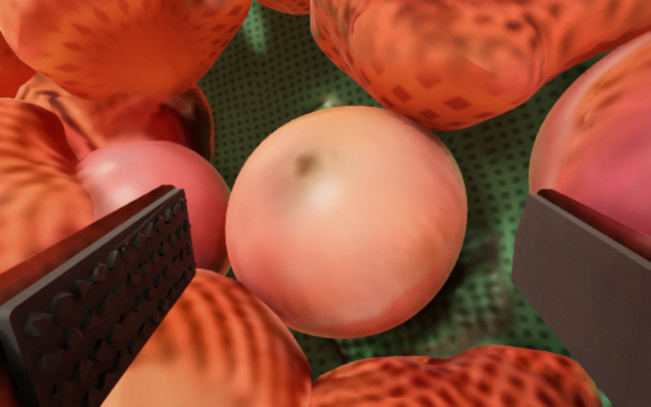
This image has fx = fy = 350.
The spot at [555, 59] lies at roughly 9.0 centimetres from the camera.
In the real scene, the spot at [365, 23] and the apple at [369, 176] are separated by 4.4 centimetres, point to point.
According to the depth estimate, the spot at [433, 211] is 9.8 centimetres from the camera.
